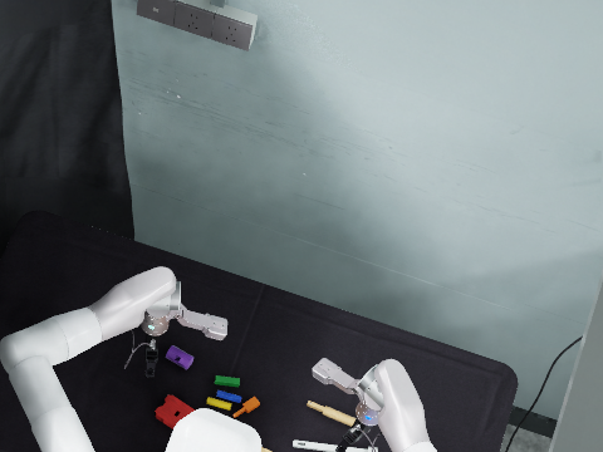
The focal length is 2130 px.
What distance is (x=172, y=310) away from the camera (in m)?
4.339

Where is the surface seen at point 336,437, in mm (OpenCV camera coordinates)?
(75, 460, 4629)

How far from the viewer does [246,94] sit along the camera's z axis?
4.765m

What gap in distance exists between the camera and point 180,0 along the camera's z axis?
4518mm

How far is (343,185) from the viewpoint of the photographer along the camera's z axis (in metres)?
4.934

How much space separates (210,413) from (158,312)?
0.516 metres

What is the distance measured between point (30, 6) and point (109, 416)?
0.896 metres

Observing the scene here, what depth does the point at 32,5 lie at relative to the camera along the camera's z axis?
439.4 centimetres

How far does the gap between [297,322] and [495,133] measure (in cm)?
62.0

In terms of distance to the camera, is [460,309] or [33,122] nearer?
[33,122]

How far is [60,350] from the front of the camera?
4.123 metres

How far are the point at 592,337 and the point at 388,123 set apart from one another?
218.8 cm

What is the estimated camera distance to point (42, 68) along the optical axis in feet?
15.241

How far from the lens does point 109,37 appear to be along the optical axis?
458.9cm

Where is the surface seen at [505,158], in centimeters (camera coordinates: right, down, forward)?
(44.7, -14.7, 466.8)

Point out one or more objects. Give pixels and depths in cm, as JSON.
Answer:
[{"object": "handle", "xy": [348, 419], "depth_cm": 463.5}]

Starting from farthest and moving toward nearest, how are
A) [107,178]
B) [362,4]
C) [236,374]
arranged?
[107,178]
[236,374]
[362,4]

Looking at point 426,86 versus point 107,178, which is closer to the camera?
point 426,86
